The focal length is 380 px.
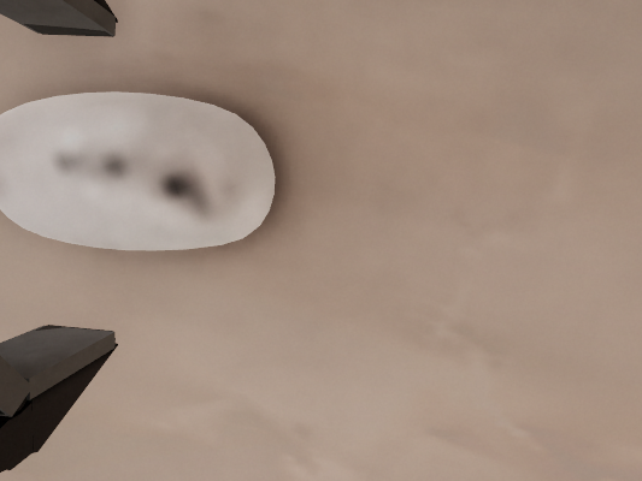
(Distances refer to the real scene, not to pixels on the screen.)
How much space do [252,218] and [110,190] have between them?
0.051 m

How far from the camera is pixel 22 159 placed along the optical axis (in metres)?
0.137

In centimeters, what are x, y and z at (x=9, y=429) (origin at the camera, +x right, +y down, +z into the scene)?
(-8.0, 4.8, 9.6)

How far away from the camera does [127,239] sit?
0.477 feet

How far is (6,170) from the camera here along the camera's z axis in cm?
14.0

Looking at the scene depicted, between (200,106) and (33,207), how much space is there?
0.073 metres

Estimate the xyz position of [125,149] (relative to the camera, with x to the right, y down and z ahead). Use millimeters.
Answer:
(-70, -32, 133)

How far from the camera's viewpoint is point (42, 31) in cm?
12.6

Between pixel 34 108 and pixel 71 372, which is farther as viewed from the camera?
pixel 34 108

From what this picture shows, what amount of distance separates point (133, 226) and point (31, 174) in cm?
4.0

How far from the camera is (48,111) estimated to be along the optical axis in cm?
13.5

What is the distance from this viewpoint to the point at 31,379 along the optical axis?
101 millimetres

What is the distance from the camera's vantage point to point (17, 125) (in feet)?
0.447

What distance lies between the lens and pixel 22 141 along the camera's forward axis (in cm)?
13.6

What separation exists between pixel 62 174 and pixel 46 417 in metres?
0.081

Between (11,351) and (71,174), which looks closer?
(11,351)
